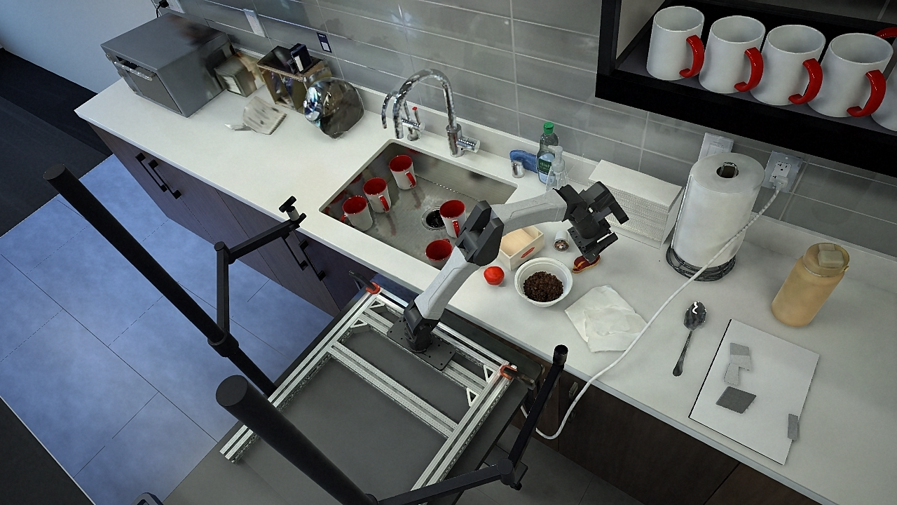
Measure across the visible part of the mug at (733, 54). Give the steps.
True span ≈ 9.5 cm
Opposite edges: (705, 48), (763, 62)
Span in the image = √((763 − 705)² + (62 − 48)²) = 60 px
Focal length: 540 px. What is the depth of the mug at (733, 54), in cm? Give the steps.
Distance from the camera = focal length × true span ÷ span in the image = 540 × 9.5 ÷ 60 = 85.5 cm
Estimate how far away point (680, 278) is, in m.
1.475
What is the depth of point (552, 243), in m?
1.617
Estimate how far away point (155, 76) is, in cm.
218.6
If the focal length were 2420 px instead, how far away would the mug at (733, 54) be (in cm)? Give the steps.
Distance from the camera = focal length × true span ÷ span in the image = 2420 × 9.5 ÷ 60 = 383.2 cm
